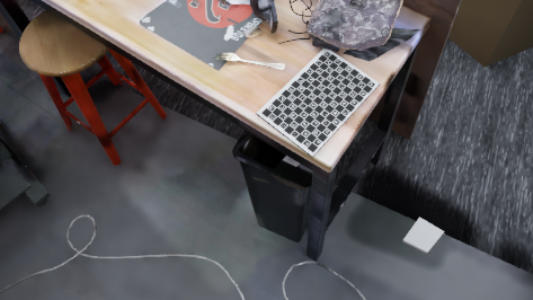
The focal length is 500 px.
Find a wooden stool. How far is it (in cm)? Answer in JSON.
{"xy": [56, 40], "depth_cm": 184.6}
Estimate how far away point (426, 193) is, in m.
2.276
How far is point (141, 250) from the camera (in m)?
2.100
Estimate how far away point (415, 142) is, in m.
2.410
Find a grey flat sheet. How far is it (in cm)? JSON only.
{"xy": [180, 21], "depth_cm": 149.2}
